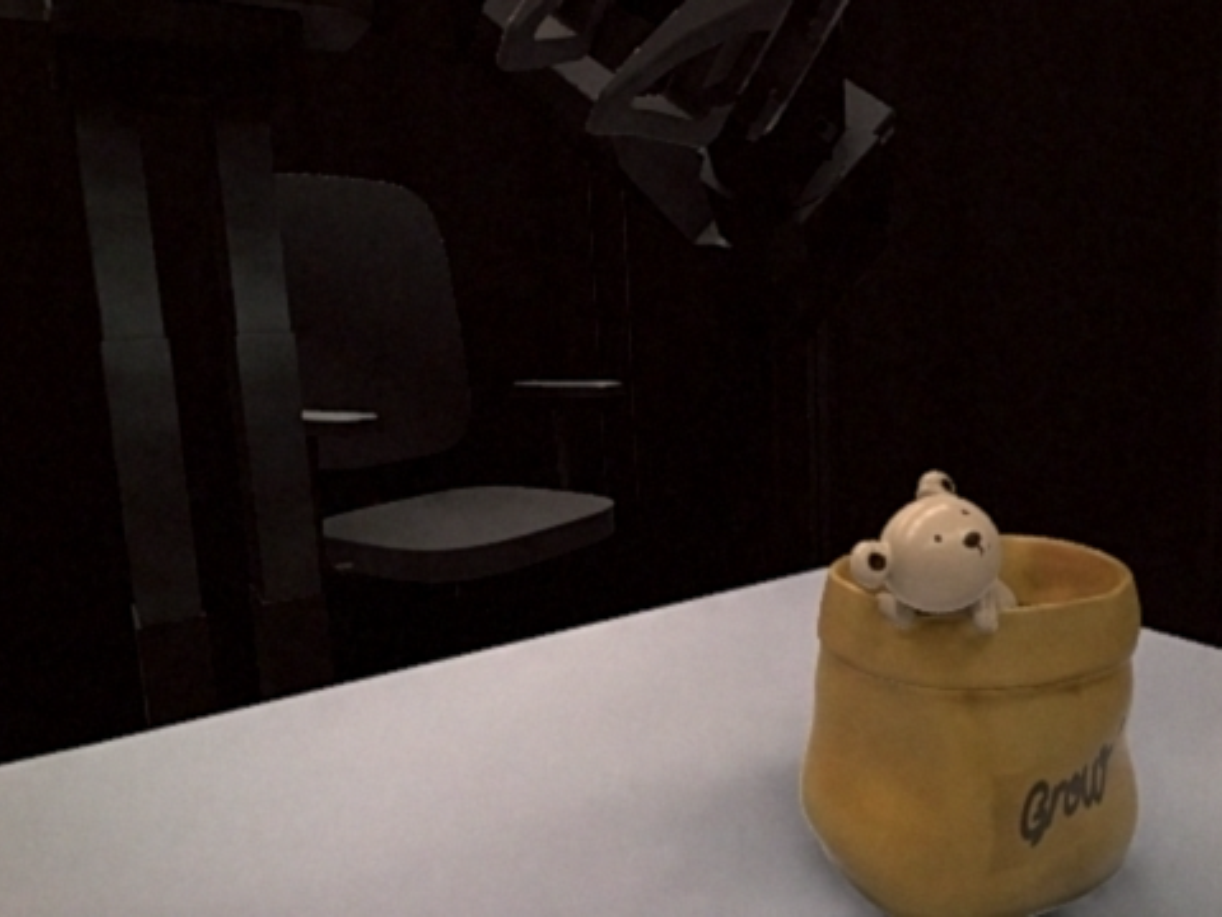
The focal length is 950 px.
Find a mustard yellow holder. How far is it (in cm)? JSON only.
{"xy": [978, 711], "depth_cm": 21.2}
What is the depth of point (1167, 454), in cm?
145.9
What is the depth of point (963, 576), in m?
0.203
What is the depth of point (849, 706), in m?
0.234
